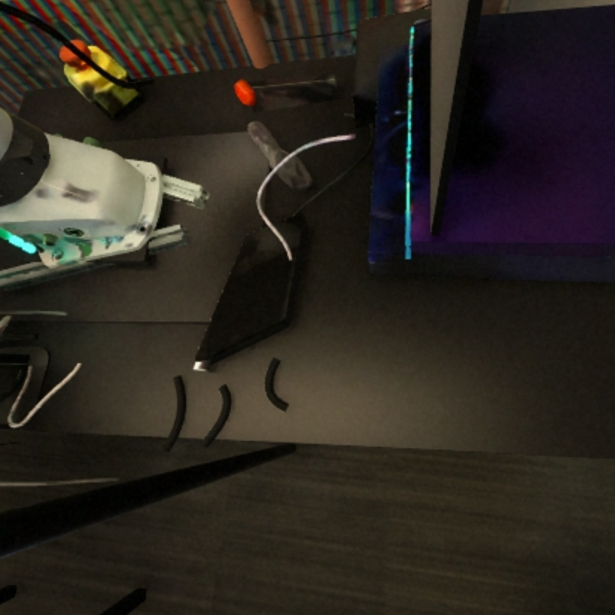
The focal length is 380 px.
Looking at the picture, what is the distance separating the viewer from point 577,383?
0.425 meters

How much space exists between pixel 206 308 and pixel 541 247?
41.8 centimetres

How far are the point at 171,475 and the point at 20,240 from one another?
1.245ft

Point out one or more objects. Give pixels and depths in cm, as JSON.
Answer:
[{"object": "computer", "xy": [493, 171], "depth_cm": 40.7}, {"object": "dark rectangular box", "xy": [396, 146], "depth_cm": 47.5}, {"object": "flat black box", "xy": [259, 298], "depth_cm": 50.1}]

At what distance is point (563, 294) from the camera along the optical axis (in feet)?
1.494

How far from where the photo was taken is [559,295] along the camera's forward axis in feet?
1.496

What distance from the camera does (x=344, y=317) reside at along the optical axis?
1.652ft

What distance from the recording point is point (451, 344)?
0.466m

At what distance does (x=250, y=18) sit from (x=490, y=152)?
431 millimetres

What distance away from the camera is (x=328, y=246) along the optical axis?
0.538 m

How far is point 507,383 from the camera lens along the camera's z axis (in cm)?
44.0

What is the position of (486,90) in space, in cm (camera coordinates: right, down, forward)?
(21.2, -25.7, 43.8)

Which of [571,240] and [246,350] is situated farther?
[246,350]

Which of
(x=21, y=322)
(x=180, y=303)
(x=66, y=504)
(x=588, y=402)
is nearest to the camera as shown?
(x=66, y=504)

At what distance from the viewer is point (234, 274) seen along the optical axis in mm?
518

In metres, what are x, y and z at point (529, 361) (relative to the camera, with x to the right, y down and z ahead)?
(0.268, 0.065, 0.442)

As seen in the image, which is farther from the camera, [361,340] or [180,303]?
[180,303]
